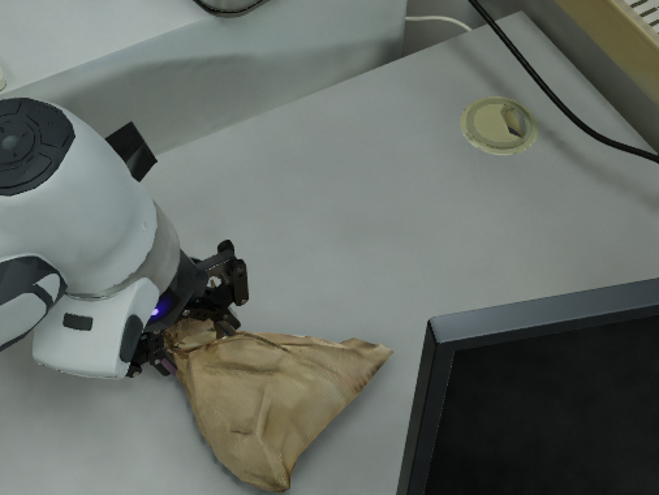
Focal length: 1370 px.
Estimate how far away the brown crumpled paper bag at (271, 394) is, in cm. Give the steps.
True size ≈ 12.1 cm
Endpoints: (259, 488), (279, 333)
Apparent size = √((279 − 259)² + (488 − 333)²) = 156 px
Depth = focal length × true size / apparent size = 1370 × 12.1 / 156 = 106.3 cm
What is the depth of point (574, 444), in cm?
62.8
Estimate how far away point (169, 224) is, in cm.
92.5
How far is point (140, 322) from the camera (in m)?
0.906
